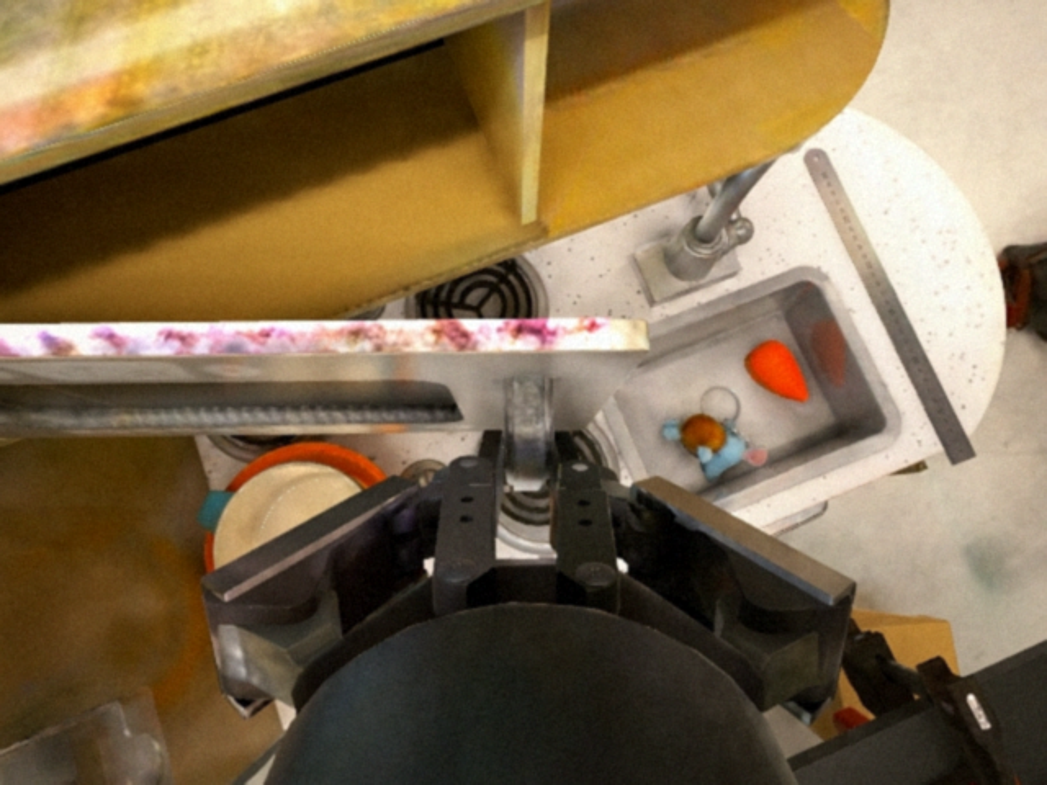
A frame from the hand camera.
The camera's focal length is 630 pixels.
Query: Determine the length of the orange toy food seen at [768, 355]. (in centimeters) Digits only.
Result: 7.3
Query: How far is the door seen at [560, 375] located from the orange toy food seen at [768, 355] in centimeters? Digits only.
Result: 50.1
